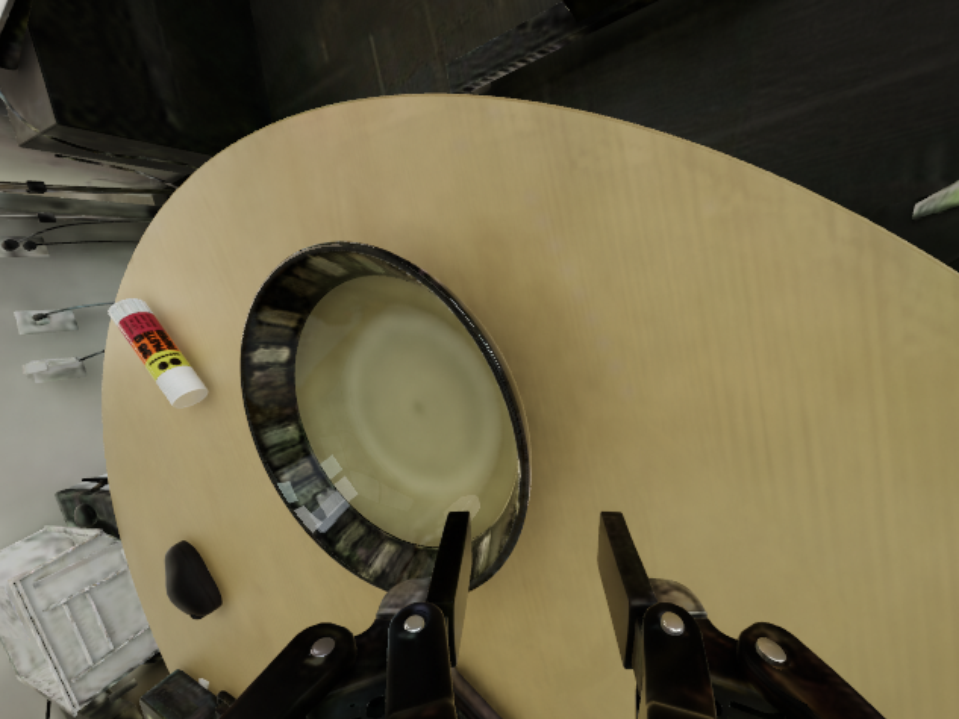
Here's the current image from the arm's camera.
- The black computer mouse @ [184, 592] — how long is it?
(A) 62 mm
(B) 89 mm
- B
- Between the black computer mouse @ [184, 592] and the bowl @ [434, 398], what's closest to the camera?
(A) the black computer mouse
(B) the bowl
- B
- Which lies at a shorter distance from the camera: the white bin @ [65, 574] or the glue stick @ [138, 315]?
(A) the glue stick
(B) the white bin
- A
